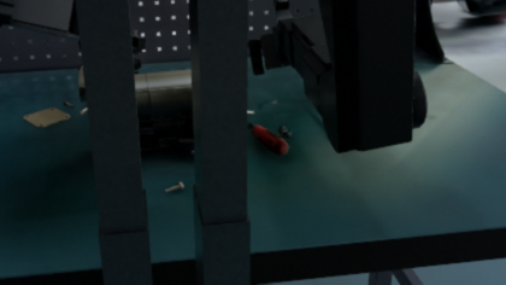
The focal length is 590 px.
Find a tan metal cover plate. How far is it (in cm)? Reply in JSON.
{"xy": [54, 115], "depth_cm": 112.2}
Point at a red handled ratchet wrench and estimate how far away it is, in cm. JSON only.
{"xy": [259, 134], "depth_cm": 97.4}
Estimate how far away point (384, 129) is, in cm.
68.1
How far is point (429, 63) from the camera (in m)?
1.358
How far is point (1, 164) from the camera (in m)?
0.947
